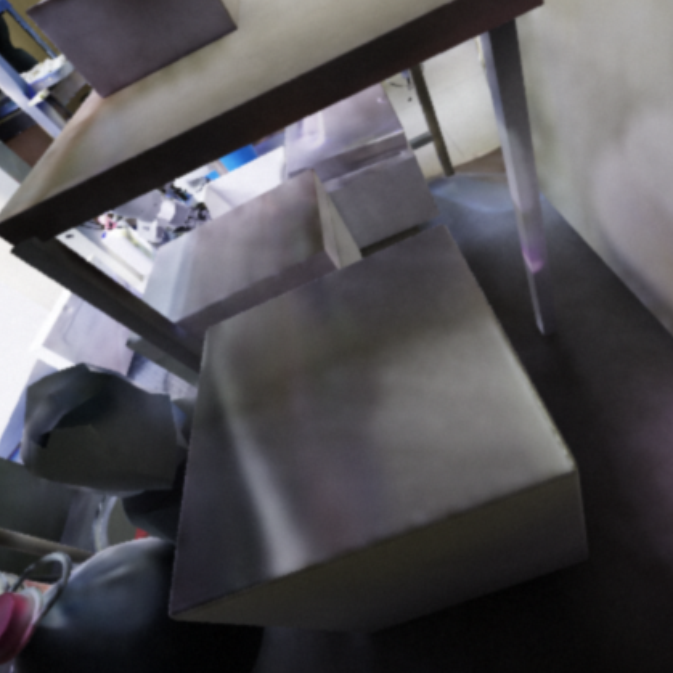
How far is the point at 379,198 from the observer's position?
1013 millimetres

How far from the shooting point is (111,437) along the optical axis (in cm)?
62.9

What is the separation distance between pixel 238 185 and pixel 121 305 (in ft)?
2.56

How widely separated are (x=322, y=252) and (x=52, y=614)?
642mm

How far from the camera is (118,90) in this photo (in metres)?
0.77

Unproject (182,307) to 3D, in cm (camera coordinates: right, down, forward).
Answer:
(-29.5, -8.2, 83.6)

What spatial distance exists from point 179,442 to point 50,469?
17.0 cm

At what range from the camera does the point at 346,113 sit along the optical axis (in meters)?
1.03

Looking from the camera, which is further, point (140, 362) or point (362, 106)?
point (140, 362)

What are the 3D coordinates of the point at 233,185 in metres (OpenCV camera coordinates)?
(-0.339, -0.536, 1.328)

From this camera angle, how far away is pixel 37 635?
70.2 centimetres

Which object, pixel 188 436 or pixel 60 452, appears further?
pixel 188 436

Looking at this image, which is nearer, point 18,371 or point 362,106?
point 362,106

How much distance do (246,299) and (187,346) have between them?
0.14 metres

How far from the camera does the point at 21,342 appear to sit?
6.948 ft

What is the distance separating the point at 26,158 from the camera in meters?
1.63

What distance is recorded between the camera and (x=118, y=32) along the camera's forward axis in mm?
683
